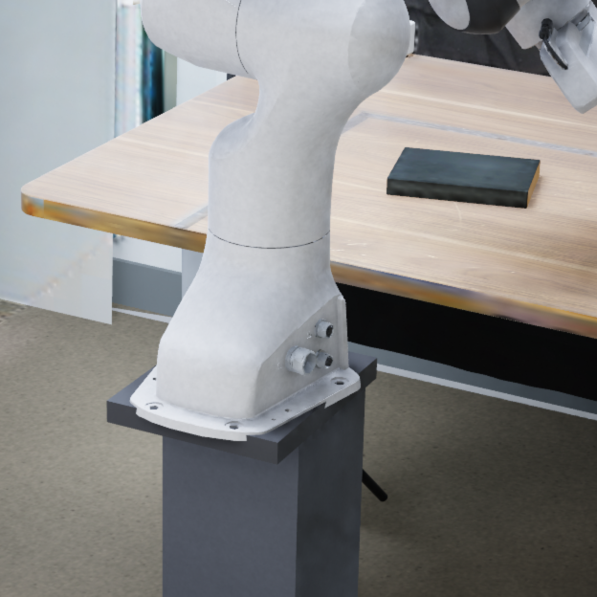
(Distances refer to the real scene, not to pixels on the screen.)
Operator: What is the direct line distance between the spot at pixel 433,309 and the spot at pixel 524,324? Roughly is fine.
Robot: 14 cm
Operator: Give me the depth of the black lid at 435,165. Roughly is fine.
Robot: 258 cm
Operator: Estimate the camera's range to the spot at pixel 507,10. Roughly is fine.
Robot: 213 cm
Operator: Please compare the spot at pixel 132,181 and the spot at pixel 562,363 and say which is nearer to the camera.
Robot: The spot at pixel 132,181
Operator: what depth is the spot at pixel 433,309 at
Roughly is fine.
Robot: 322 cm
Operator: Is the spot at pixel 475,289 nearer the camera than the spot at pixel 524,324 is? Reply YES or NO.
Robot: YES
Operator: I'd like the distance from the camera to the spot at pixel 561,491. Roughly is fine.
Robot: 376 cm
Operator: Compute the norm of the vector from the black lid at 435,165 to the spot at pixel 562,363. Roughly is fine.
Robot: 65 cm
